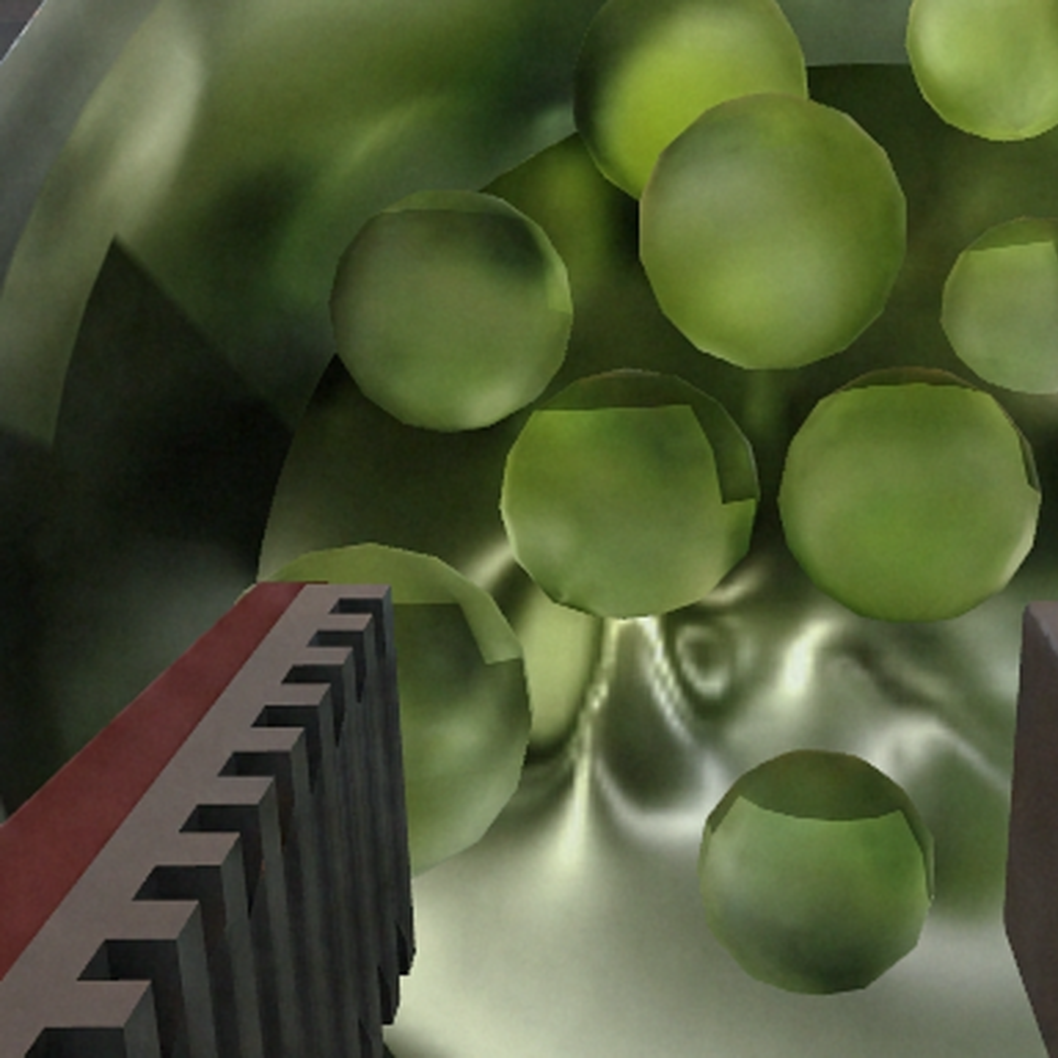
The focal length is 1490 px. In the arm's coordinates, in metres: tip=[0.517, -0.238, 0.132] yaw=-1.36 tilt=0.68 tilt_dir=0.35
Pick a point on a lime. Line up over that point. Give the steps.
Lime: pixel (841, 905)
Where the gripper would land: (774, 903)
Error right in the image ≈ 0.005 m
Error up in the image ≈ 0.000 m
Image right, in the arm's axes = (cos(yaw), sin(yaw)) = (cos(-1.36), sin(-1.36)) = (0.209, -0.978)
Image up, in the arm's axes = (-sin(yaw), cos(yaw)) = (0.978, 0.209)
Move = error right · image right + error up · image up = 0.005 · (0.209, -0.978) + 0.000 · (0.978, 0.209) = (0.001, -0.005) m
Target = tip + move = (0.517, -0.238) + (0.001, -0.005) = (0.518, -0.243) m
Length of the move = √(0.001² + (-0.005)²) = 0.005 m
Already lined up (within 0.02 m)? 0.005 < 0.02, so yes
